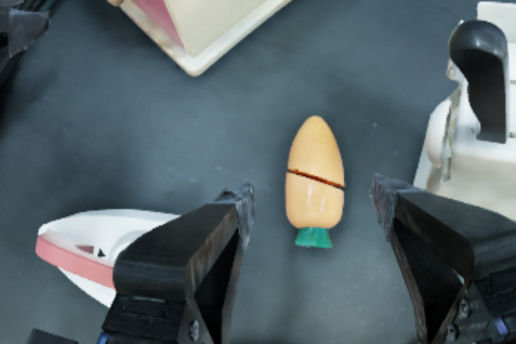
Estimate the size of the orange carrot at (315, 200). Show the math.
Real size ≈ 3.8 cm
Edge pixels: (315, 177), (315, 245)
Apparent size = 245 - 177 = 68 px
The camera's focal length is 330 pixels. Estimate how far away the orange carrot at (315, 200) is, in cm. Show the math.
Depth = focal length × real size / apparent size = 330 × 3.8 / 68 = 18.4 cm
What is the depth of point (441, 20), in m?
0.274
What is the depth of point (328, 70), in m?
0.247
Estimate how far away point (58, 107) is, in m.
0.226
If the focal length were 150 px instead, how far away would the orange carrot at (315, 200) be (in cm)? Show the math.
Depth = focal length × real size / apparent size = 150 × 3.8 / 68 = 8.4 cm
